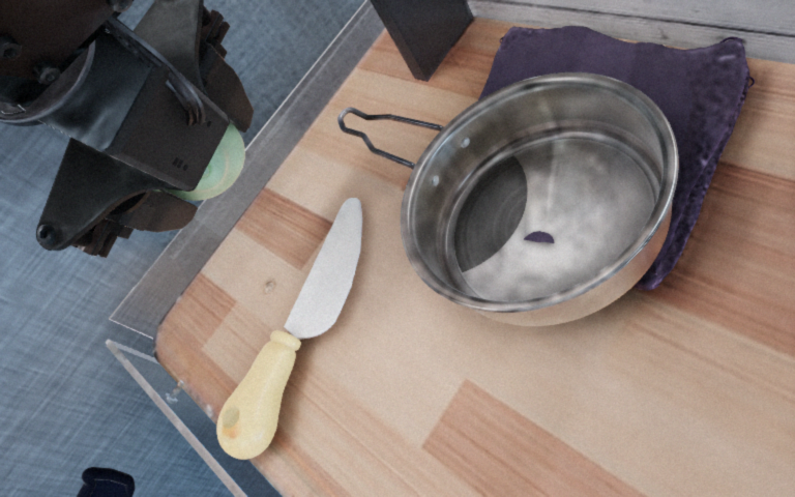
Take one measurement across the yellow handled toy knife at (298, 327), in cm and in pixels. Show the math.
Actual size ≈ 12.4 cm
Endpoints: (230, 455), (361, 211)
Size in pixels = sqrt((361 - 230)^2 + (455 - 211)^2) = 277 px
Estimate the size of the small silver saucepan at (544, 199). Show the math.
Actual size ≈ 9.6 cm
Endpoints: (400, 224), (676, 178)
Size in pixels = sqrt((676 - 400)^2 + (224 - 178)^2) = 280 px
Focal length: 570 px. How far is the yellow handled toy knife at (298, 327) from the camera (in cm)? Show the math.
Distance = focal length * actual size / size in pixels = 570 * 12.4 / 277 = 25.5 cm
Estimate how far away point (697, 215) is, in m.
0.203
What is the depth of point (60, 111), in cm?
14.5
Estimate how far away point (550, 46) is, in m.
0.263
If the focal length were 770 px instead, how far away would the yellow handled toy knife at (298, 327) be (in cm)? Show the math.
Distance = focal length * actual size / size in pixels = 770 * 12.4 / 277 = 34.5 cm
